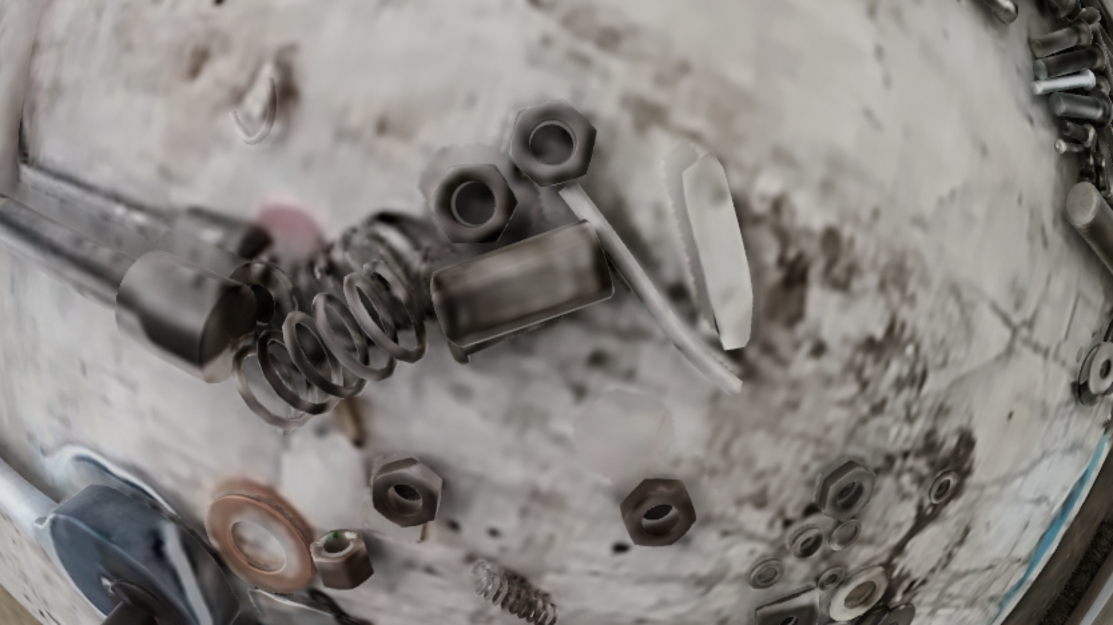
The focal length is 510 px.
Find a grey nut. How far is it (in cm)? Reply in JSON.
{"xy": [859, 497], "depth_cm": 9.1}
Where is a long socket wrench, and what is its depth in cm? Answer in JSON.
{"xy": [179, 307], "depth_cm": 7.1}
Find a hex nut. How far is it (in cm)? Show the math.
Position in the image: (579, 167)
Edge pixels: (519, 110), (585, 175)
Apparent size = sqrt((585 - 519)**2 + (175 - 110)**2) = 93 px
Actual size ~ 1.5 cm
Distance from the camera = focal length * actual size / apparent size = 510 * 1.5 / 93 = 8.2 cm
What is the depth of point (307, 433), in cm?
9.8
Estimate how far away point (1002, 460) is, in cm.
9.3
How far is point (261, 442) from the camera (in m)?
0.099
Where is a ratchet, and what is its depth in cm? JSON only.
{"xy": [159, 597], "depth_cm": 8.7}
